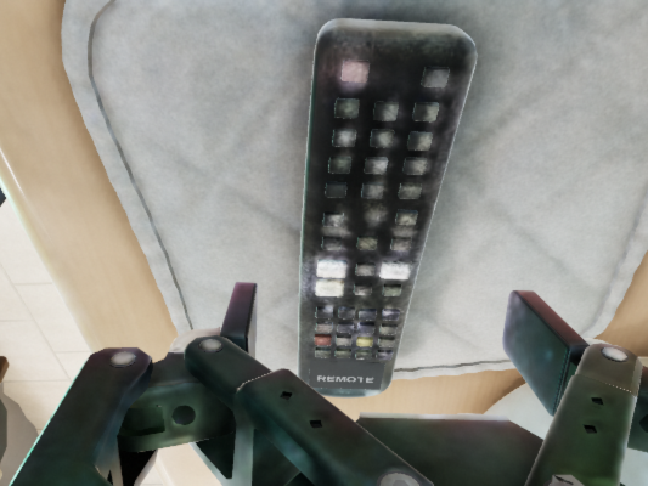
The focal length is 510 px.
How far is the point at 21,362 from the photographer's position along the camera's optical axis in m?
1.690

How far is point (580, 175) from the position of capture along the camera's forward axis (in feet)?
0.622

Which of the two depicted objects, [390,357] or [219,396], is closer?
[219,396]

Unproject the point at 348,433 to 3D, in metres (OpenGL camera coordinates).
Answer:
(0.004, -0.031, -0.084)

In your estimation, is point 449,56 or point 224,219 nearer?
point 449,56

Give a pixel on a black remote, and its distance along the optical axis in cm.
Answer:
[367,122], 14.9 cm

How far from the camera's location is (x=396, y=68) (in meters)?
0.139

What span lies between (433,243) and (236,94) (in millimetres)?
97

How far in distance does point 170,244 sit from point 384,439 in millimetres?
141

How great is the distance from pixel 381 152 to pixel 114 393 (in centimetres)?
9.9

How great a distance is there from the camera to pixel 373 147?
15.5 centimetres

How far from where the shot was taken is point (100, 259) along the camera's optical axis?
224 mm

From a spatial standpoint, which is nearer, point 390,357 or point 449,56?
point 449,56

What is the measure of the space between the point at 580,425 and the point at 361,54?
10.1cm

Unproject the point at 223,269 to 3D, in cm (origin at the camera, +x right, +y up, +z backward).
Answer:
(-4.3, -1.1, -21.5)

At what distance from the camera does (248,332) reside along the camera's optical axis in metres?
0.129

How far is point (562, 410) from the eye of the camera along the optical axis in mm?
94

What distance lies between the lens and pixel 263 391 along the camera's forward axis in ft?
0.306
